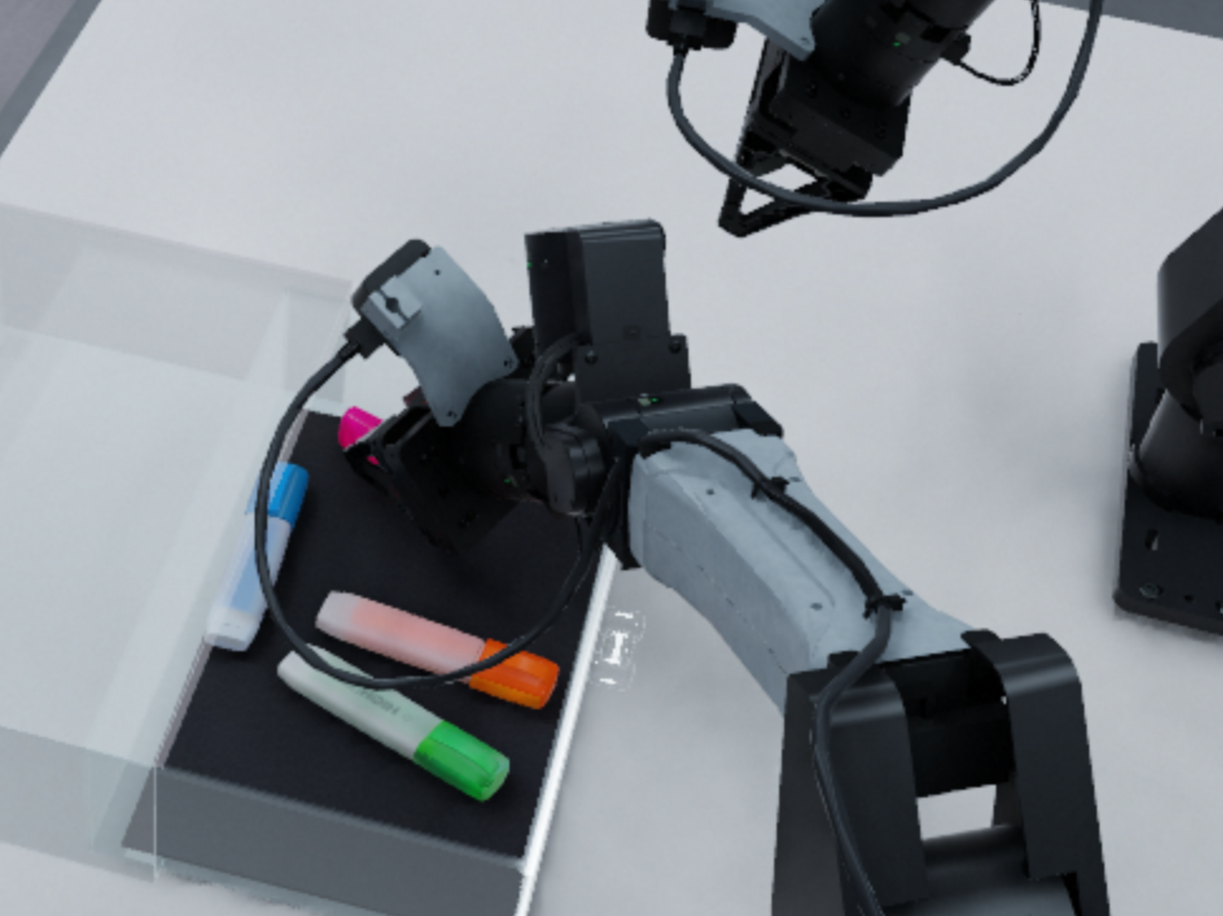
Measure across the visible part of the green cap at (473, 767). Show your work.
Real size ≈ 4.1 cm
Edges: (423, 737), (501, 784)
Apparent size = √((501 − 423)² + (784 − 737)²) = 91 px
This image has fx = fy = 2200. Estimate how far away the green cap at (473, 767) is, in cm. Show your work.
Depth = focal length × real size / apparent size = 2200 × 4.1 / 91 = 99.1 cm
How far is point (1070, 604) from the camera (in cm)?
111.6
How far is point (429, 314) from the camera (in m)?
1.028
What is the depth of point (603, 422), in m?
0.888
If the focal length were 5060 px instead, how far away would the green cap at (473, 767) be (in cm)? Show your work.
Depth = focal length × real size / apparent size = 5060 × 4.1 / 91 = 228.0 cm
